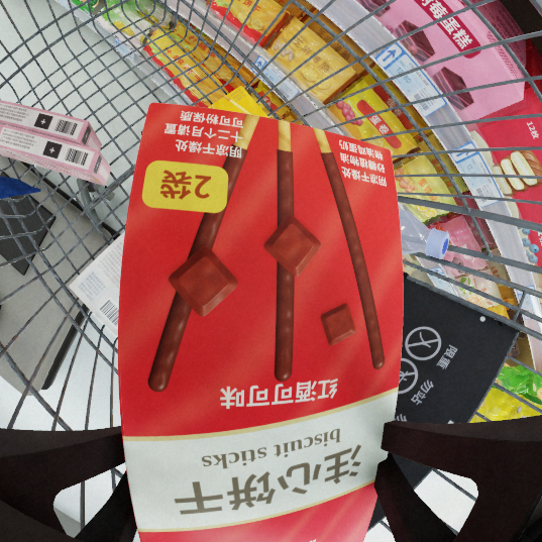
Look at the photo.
[request] The gray wire shopping cart at (470, 334): more than 30 centimetres from the lens or not? Return a boolean.
[reply] false
[request] The small pink box at (13, 111): more than 10 centimetres from the lens or not? Return a boolean.
[reply] true
[request] The red snack box at (261, 392): more than 10 centimetres from the lens or not? Return a boolean.
[reply] false
[request] The spot at pixel (11, 124): more than 9 centimetres from the lens or not? Return a boolean.
[reply] true
[request] The spot at pixel (101, 384): more than 90 centimetres from the lens or not? Return a boolean.
[reply] false
